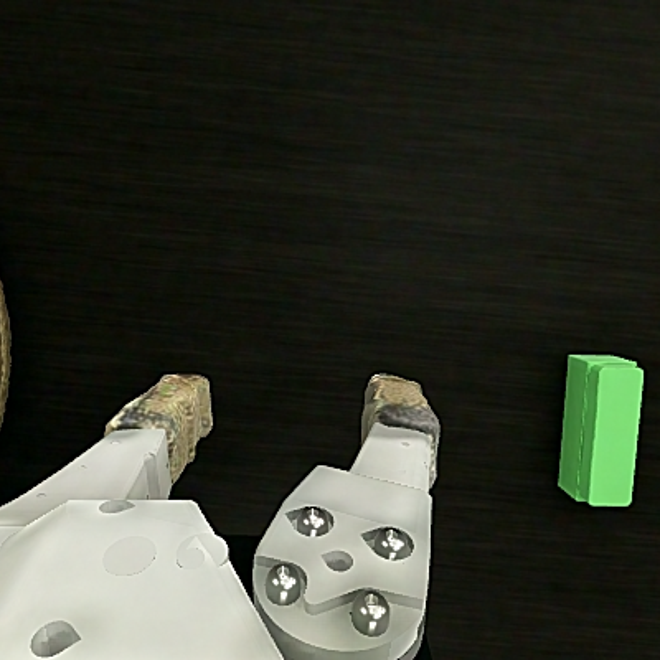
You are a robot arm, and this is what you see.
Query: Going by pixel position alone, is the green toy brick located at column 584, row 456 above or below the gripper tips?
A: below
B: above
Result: A
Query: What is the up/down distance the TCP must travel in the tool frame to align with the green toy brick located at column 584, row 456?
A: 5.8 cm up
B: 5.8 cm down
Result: B
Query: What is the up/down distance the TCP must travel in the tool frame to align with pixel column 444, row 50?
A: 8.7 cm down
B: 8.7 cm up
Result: B
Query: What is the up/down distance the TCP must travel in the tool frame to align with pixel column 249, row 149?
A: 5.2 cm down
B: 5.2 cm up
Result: B
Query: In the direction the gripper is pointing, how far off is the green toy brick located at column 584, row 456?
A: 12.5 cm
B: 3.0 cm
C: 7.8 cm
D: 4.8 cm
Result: D
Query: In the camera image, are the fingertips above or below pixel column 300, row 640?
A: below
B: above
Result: B
